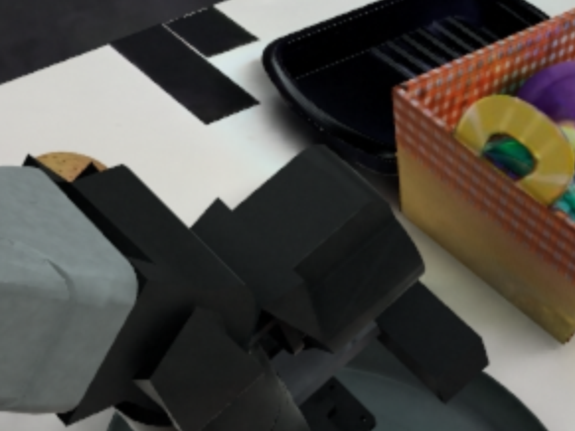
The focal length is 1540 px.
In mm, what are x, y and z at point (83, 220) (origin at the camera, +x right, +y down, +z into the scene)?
(-62, 2, 470)

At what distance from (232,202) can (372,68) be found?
0.196 meters

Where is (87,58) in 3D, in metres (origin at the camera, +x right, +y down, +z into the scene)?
(-0.138, -0.108, 1.067)

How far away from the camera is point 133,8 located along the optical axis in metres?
2.478

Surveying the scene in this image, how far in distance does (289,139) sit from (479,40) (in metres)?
0.211

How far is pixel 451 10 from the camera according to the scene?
3.894ft

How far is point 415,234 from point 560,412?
0.160m

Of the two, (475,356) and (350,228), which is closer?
(350,228)

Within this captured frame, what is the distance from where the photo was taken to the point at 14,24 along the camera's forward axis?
2.387 metres

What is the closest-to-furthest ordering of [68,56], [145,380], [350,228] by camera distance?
[145,380], [350,228], [68,56]

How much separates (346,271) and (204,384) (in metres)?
0.081

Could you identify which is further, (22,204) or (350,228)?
(350,228)

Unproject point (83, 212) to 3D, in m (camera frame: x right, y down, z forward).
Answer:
(-0.065, -0.001, 0.490)

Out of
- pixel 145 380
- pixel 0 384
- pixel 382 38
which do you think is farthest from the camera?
pixel 382 38

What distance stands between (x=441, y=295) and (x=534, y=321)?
59mm

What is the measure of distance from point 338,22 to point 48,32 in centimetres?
135.9

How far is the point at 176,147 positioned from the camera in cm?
101.0

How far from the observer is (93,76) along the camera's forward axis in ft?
3.454

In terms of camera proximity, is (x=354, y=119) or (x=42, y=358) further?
(x=354, y=119)

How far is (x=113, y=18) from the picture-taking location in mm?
2447

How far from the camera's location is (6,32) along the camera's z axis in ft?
7.769

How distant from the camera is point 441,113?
97.6 cm

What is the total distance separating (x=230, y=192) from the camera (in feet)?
3.231
